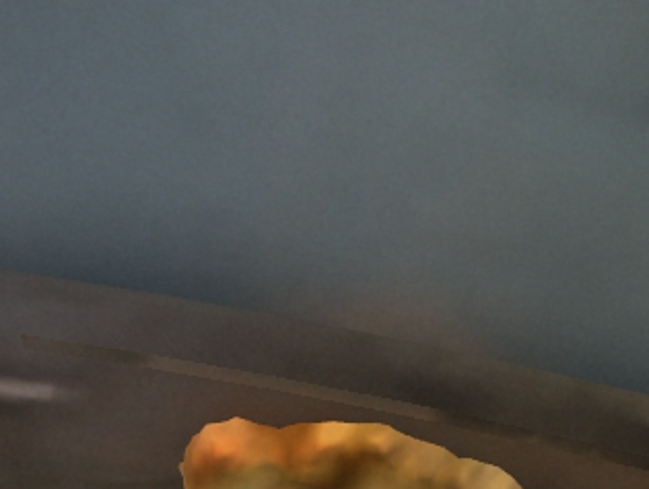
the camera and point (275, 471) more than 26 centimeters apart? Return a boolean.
False
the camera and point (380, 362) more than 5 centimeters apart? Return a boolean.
True
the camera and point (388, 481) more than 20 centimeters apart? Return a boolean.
False
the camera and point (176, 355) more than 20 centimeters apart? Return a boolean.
False
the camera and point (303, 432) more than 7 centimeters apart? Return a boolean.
True
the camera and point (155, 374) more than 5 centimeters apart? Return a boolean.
True
